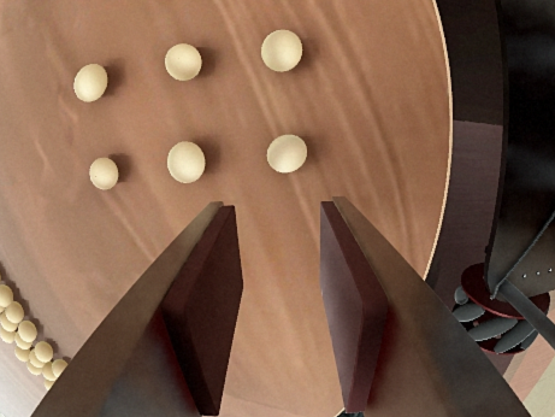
The arm's lateral step to align the jaws with the cream rounded ball located at (104, 177) is 6.4 cm to the left.
From the lens, the cream rounded ball located at (104, 177) is about 9.2 cm away.
Relative to where the gripper currently aims, the spot at pixel (23, 311) lies 16.1 cm to the left and 6.3 cm down.
Along the gripper's pointing direction, the spot at pixel (23, 311) lies ahead of the fingertips by 3.3 cm.
The side-to-side move that centers the gripper on the spot at pixel (300, 152) is 0.6 cm to the right.
The side offset from the fingertips to the spot at pixel (505, 10) works out to 23.9 cm to the right.
